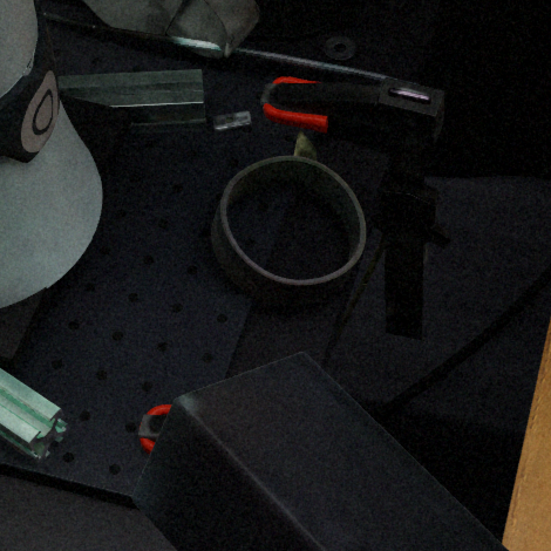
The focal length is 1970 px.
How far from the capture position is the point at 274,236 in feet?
3.577

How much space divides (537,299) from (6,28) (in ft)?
4.067

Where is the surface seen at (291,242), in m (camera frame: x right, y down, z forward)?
(0.009, -0.019, 1.103)

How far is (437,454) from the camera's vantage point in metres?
1.980

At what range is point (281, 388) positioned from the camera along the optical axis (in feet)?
1.523

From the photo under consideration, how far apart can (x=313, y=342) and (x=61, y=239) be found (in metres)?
0.147

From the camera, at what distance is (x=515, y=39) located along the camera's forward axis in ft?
6.431

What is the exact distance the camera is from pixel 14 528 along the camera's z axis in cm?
101.3

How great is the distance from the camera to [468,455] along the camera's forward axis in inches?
77.84

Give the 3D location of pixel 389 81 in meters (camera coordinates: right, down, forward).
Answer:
(0.064, -0.109, 1.104)

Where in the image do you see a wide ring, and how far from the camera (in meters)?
(265,284), 1.053 meters

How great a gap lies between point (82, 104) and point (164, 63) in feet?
0.244

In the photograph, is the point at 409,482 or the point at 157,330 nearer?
the point at 409,482

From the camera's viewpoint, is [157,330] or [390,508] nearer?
[390,508]

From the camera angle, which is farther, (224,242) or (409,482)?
(224,242)

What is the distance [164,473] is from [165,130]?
26.96 inches

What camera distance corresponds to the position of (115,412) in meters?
1.033

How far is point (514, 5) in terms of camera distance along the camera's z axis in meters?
1.915
